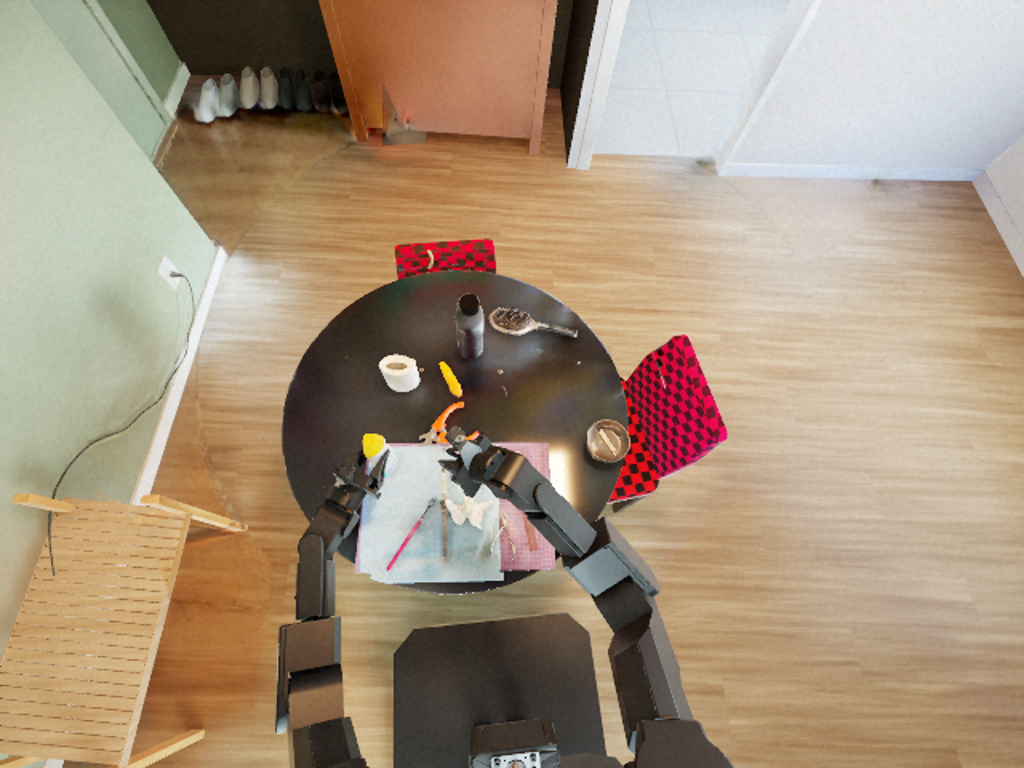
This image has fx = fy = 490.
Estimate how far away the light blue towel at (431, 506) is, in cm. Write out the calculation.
Actual span ≈ 31.2 cm
Opposite edges: (431, 446), (431, 582)
Apparent span = 582 - 446 = 136 px
Distance = focal length · actual span / apparent span = 490 · 31.2 / 136 = 112.4 cm
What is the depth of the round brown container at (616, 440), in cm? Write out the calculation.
Actual span ≈ 11.0 cm
Opposite edges: (585, 440), (630, 440)
Apparent span = 630 - 585 = 45 px
Distance = focal length · actual span / apparent span = 490 · 11.0 / 45 = 119.8 cm
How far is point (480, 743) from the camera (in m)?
0.51
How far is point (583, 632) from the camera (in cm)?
152.7
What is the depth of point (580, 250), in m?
2.45
